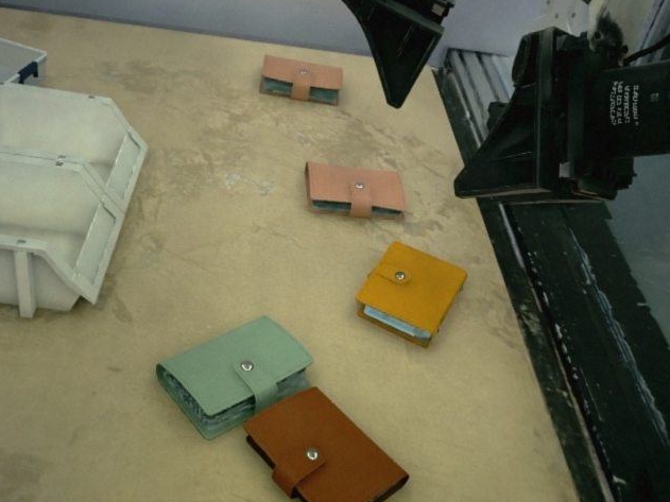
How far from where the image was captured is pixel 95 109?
0.807 metres

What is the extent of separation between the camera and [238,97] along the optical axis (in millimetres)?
1014

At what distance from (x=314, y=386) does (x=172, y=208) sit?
27.3 centimetres

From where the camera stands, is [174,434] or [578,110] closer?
[578,110]

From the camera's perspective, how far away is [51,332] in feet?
2.176

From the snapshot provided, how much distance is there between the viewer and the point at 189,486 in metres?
0.576

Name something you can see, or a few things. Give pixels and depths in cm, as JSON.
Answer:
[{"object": "brown card holder", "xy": [335, 466], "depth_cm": 58.9}, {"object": "green card holder", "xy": [233, 377], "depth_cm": 62.4}, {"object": "pink card holder", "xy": [366, 202], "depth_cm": 84.8}, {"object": "yellow card holder", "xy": [406, 284], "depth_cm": 75.4}]

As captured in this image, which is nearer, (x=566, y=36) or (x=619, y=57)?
(x=566, y=36)

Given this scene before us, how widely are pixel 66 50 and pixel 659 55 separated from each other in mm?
865

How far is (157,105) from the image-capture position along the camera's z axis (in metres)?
0.964

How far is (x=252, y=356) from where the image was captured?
0.645 metres

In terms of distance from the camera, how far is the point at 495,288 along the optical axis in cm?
81.1

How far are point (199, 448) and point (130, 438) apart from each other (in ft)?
0.170

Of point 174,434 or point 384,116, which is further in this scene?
point 384,116

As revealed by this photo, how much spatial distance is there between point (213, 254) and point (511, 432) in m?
0.322

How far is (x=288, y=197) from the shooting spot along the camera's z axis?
2.845ft

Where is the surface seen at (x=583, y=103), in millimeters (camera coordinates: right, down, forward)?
(152, -90, 488)

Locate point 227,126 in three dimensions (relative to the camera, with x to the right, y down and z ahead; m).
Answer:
(-0.128, -0.148, 0.956)
